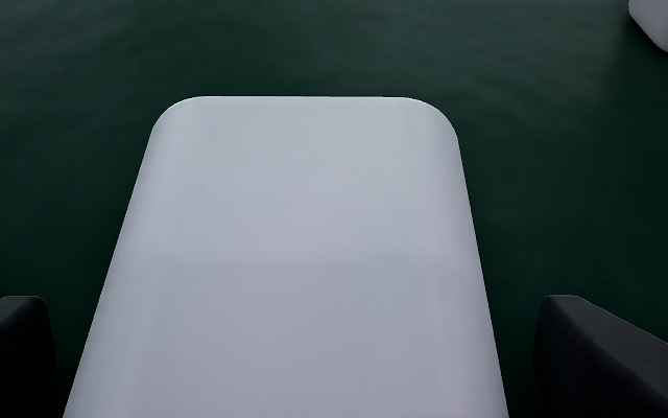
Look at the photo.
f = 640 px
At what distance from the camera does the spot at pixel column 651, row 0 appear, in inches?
5.7
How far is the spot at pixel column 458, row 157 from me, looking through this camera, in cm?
8.6
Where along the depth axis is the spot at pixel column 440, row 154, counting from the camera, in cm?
8.2
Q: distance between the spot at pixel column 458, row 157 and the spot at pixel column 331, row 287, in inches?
1.2
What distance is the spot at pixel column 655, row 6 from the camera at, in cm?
14.5
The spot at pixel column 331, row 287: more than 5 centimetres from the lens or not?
yes
